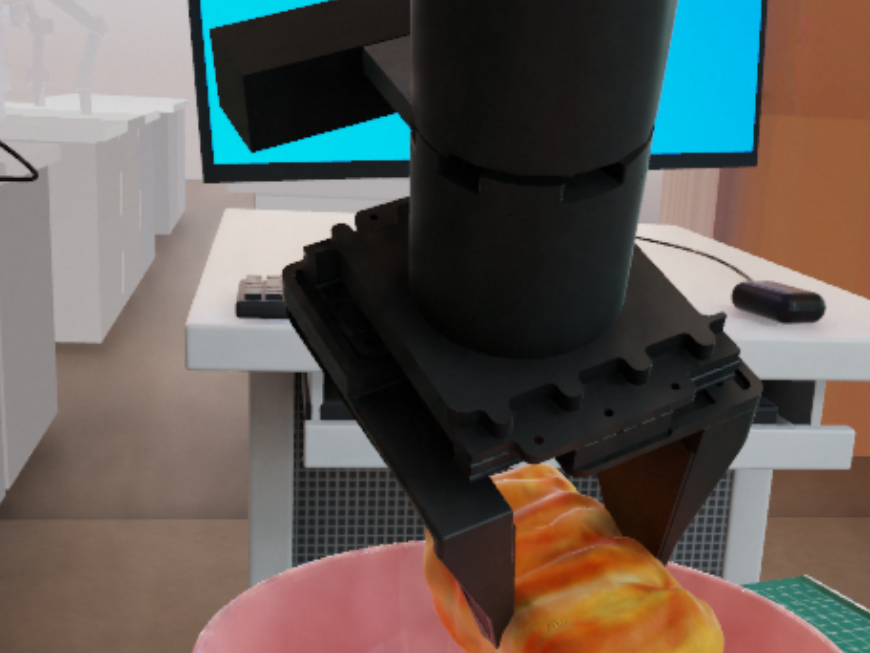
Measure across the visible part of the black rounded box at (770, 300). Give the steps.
Actual span: about 10.0 cm
Opposite edges: (732, 290), (824, 314)
Span in pixels = sqrt((824 - 732)^2 + (314 - 290)^2) = 95 px
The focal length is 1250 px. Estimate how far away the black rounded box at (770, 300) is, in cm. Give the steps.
Distance from the camera = focal length * actual span / span in pixels = 1250 * 10.0 / 95 = 131.6 cm
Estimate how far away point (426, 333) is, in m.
0.315
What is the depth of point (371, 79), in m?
0.345
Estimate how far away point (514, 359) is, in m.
0.310
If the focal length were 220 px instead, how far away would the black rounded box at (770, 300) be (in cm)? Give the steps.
Distance from the camera = focal length * actual span / span in pixels = 220 * 10.0 / 95 = 23.2 cm
